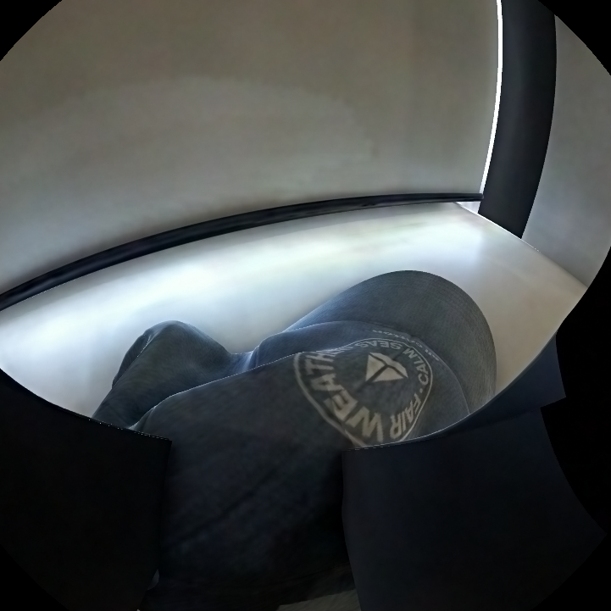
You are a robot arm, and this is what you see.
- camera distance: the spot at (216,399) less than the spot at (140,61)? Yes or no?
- Yes
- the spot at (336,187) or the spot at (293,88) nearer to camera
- The spot at (293,88)
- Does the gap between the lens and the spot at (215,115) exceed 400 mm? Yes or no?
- No
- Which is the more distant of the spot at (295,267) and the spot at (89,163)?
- The spot at (295,267)
